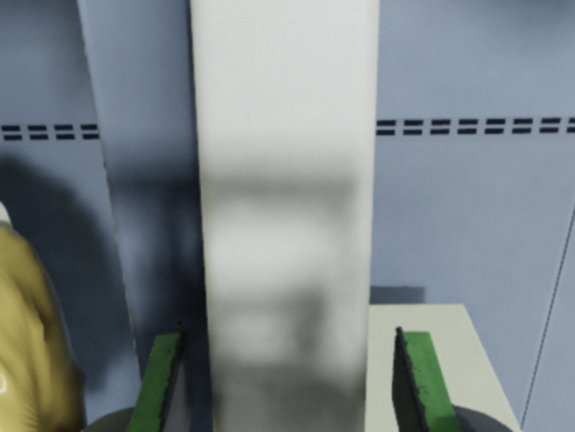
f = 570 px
Input: Please determine whether point (523, 197) is closer to the camera than point (224, 358). (Y/N)
Output: N
Input: Between point (48, 298) and point (195, 409), how far is it (cm)?
Output: 14.2 centimetres
Input: How far apart are point (224, 358) and point (406, 130) in real space, point to point (cm)?
Output: 42.5 centimetres
Input: What's the straight distance from point (523, 197) over to point (459, 19) (cm)?
Output: 19.1 centimetres
Input: Check which of point (406, 130) and point (195, 409) is farther from the camera.
Output: point (406, 130)
Input: Which of the two, point (48, 298) or point (459, 19), is further from the camera?
Output: point (459, 19)
